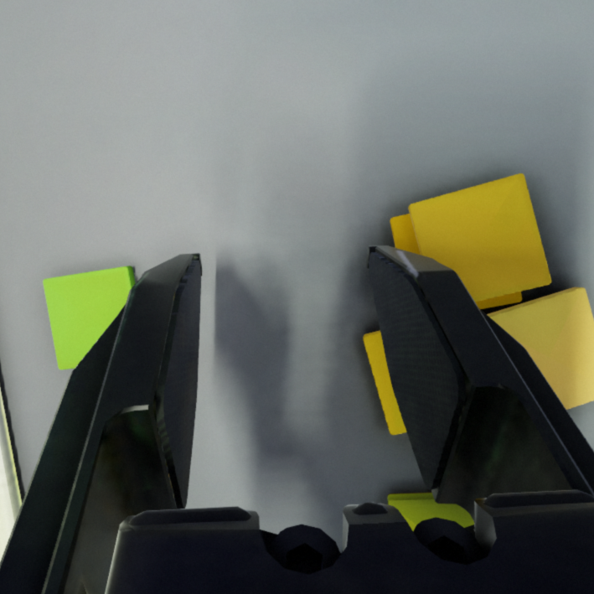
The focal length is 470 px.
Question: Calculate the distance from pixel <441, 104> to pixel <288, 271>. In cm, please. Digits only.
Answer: 5.7

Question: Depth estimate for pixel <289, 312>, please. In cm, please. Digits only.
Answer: 12.8

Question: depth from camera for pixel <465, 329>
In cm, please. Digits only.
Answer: 7.1

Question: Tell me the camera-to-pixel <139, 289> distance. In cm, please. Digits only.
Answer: 7.8

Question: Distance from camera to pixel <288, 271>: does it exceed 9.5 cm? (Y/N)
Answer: Y

